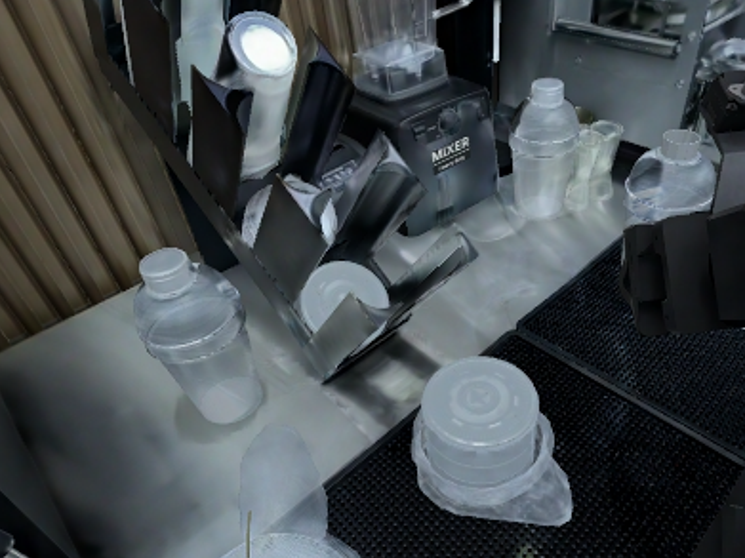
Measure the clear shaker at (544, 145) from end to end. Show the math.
Physical size ~ 16.6 cm
Endpoints: (544, 104), (544, 218)
Size in the image = 218 - 104 = 114 px
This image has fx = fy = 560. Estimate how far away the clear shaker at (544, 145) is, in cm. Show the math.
Distance from the camera = focal length * physical size / size in the image = 560 * 16.6 / 114 = 81.5 cm
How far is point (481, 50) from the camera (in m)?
0.889
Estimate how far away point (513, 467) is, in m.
0.463
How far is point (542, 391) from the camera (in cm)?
59.4
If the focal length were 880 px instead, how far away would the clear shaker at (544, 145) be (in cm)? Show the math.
Distance from the camera = focal length * physical size / size in the image = 880 * 16.6 / 114 = 128.1 cm
